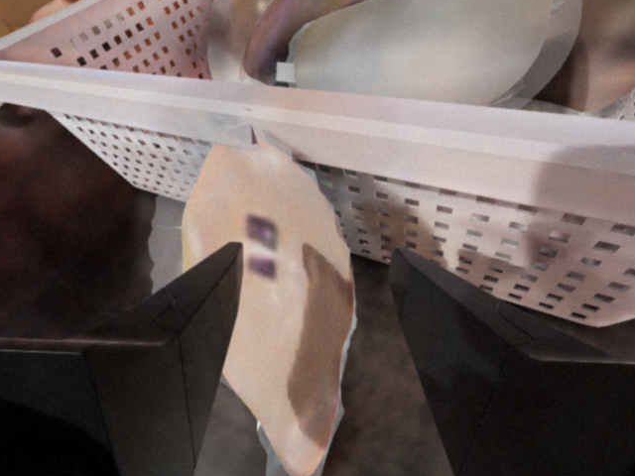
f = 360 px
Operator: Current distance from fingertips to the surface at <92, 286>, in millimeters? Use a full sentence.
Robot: The gap between the jaw tips and the surface at <92, 286> is about 188 millimeters.
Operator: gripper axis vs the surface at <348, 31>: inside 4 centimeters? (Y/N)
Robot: N
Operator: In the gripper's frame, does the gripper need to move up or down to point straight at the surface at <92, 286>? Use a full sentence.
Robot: For pointing at the surface at <92, 286>, the required vertical shift in the gripper's frame is down.
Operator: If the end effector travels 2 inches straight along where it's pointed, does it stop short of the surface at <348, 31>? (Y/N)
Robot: Y
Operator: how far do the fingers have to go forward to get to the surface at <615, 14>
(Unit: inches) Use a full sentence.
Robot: The surface at <615, 14> lies ahead of the gripper tips, along the gripper axis, by 7.2 inches.
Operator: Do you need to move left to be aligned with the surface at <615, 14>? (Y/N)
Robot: N
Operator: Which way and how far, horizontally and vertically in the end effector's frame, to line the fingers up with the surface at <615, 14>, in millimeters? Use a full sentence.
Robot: To center the surface at <615, 14> on the tool axis, the gripper moves 204 millimeters right and 79 millimeters up.
